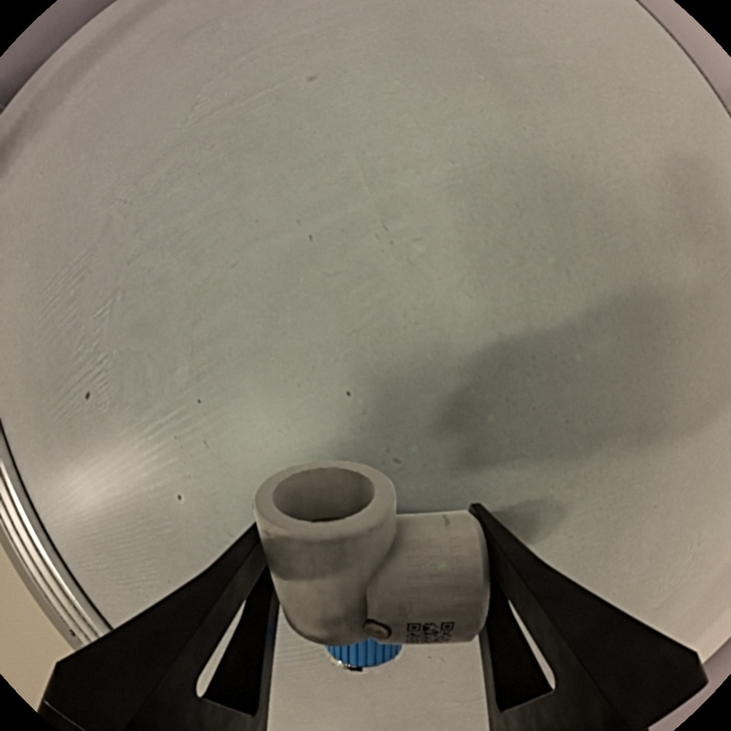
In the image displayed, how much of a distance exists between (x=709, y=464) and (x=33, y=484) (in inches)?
19.31

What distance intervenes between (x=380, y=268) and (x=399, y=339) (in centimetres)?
3.0

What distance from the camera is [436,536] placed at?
70 mm

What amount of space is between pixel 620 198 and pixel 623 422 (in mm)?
116

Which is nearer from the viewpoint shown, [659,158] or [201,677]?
[659,158]

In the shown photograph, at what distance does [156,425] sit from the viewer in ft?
0.45

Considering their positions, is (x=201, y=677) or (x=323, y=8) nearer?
(x=323, y=8)

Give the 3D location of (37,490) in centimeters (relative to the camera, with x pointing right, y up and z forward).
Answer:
(-25.3, -9.7, 15.0)

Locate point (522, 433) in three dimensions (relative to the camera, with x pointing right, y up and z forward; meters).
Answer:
(0.068, -0.030, 0.131)

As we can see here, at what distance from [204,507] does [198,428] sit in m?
0.04

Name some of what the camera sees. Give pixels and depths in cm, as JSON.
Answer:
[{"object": "pipe fitting", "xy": [366, 587], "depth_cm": 6.3}]

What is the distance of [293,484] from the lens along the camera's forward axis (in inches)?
3.24

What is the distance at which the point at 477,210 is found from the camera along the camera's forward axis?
12.5cm

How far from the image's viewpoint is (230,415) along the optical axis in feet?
0.45

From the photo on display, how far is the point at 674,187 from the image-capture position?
0.379 ft

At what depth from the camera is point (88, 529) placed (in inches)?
5.83

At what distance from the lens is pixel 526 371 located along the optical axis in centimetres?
12.9
